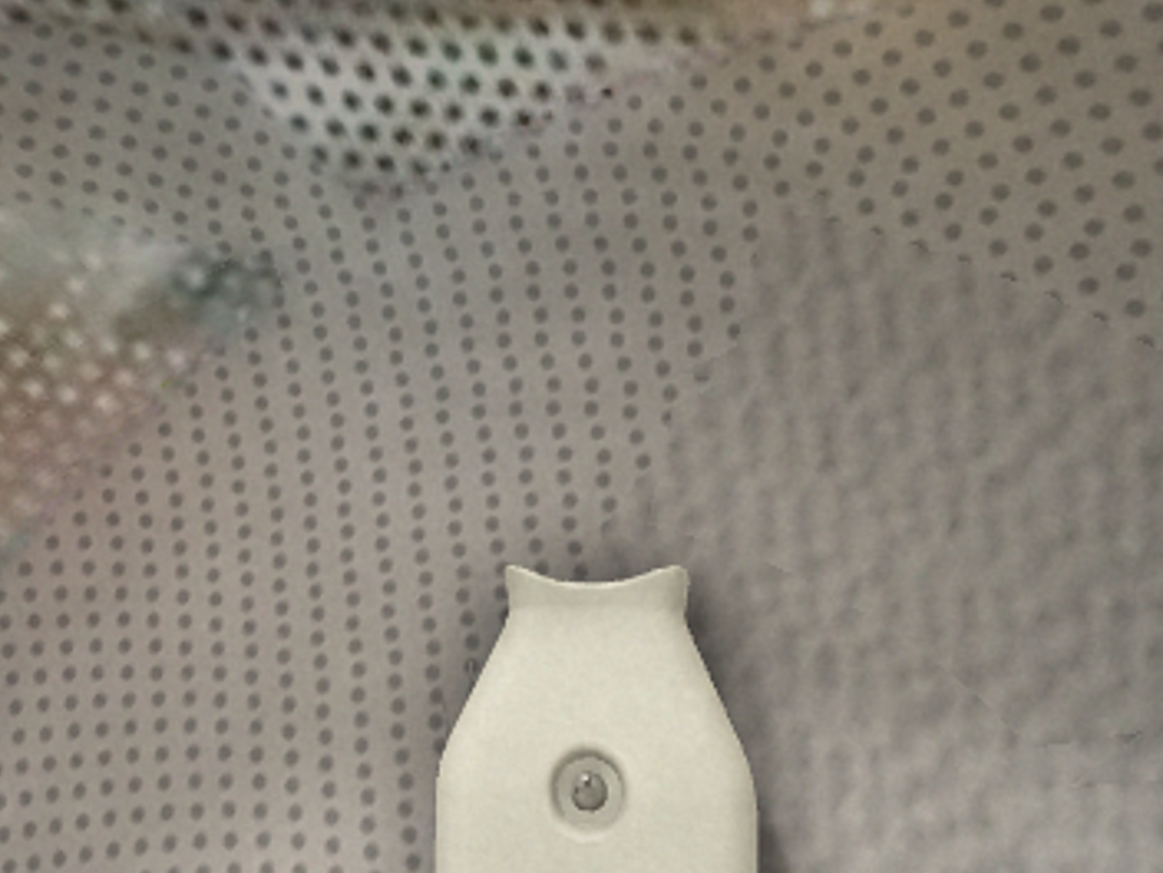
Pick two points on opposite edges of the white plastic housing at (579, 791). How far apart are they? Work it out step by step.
Physical span ≈ 3.4 cm
Edge pixels: (439, 777), (756, 810)
Apparent span = √((756 - 439)² + (810 - 777)²) = 319 px
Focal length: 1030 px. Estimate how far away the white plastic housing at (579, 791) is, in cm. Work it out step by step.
Distance from the camera = focal length × physical span / apparent span = 1030 × 3.4 / 319 = 11.0 cm
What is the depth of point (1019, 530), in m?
0.12
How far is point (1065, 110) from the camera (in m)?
0.11
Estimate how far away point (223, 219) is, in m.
0.14
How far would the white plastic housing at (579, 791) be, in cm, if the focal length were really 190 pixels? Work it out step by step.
Distance from the camera = focal length × physical span / apparent span = 190 × 3.4 / 319 = 2.0 cm
